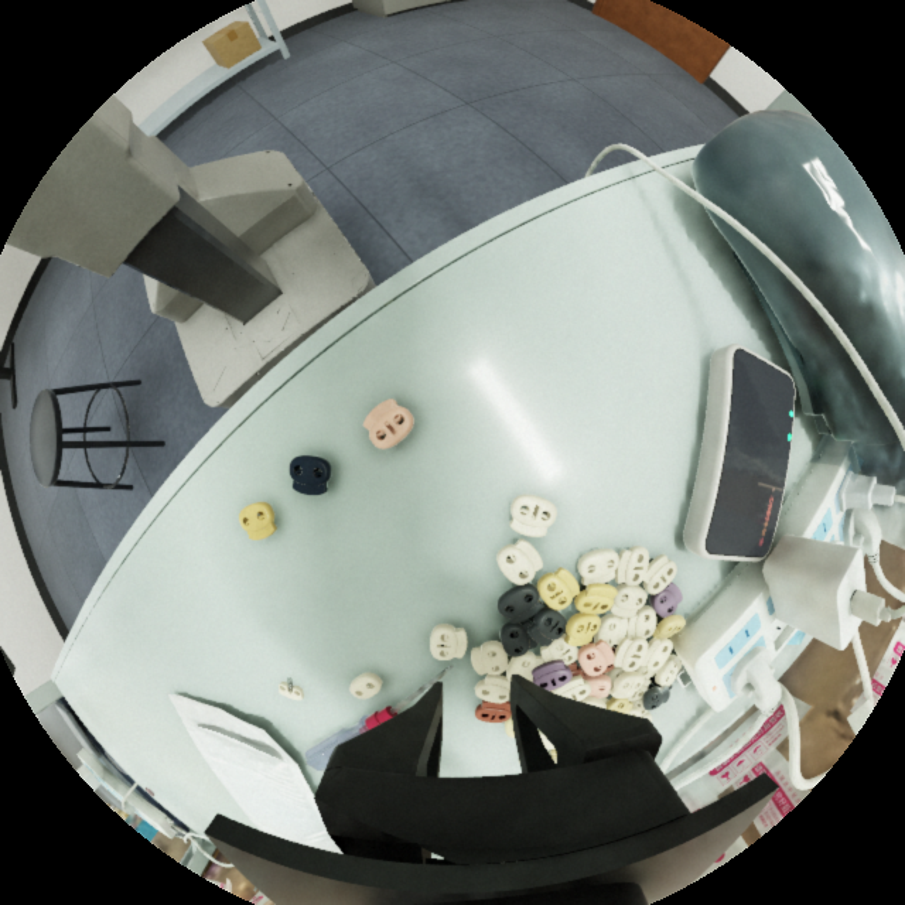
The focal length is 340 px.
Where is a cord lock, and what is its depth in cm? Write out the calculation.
Position in the image: (385, 423)
Edge pixels: (371, 441), (404, 408)
Apparent size = √((404 - 371)² + (441 - 408)²) = 47 px
Real size ≈ 1.9 cm
Depth = focal length × real size / apparent size = 340 × 1.9 / 47 = 13.7 cm
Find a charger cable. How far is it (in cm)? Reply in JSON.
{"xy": [644, 159], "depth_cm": 11.4}
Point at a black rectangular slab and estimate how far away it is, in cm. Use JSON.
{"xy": [737, 474], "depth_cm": 11.9}
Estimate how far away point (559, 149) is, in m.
0.859
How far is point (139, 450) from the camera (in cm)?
93.0
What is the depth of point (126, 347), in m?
0.909
